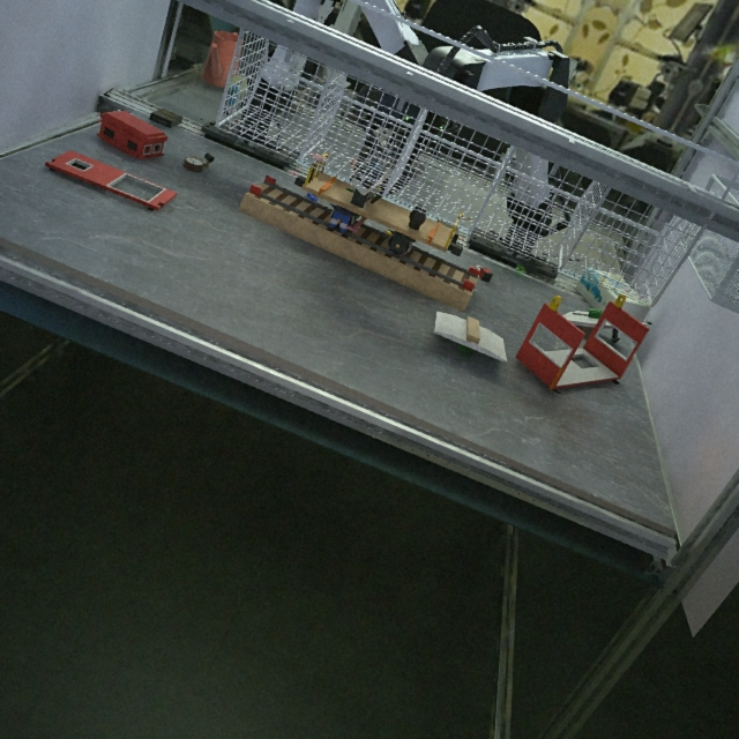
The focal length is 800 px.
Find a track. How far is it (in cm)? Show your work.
Location: (419, 265)
Edge pixels: (249, 191), (473, 292)
Size in the image = sqrt((473 - 249)**2 + (292 - 191)**2) = 246 px
Actual size ~ 43.1 cm
Distance from the camera = focal length * actual size / size in the image = 800 * 43.1 / 246 = 140.2 cm
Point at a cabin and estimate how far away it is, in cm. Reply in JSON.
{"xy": [603, 360], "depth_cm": 138.1}
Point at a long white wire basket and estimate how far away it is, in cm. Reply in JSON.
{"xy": [560, 265], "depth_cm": 89.4}
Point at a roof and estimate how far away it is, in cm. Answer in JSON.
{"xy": [467, 331], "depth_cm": 124.3}
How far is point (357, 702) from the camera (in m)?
1.57
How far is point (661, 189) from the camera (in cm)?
84.7
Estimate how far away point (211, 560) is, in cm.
173.8
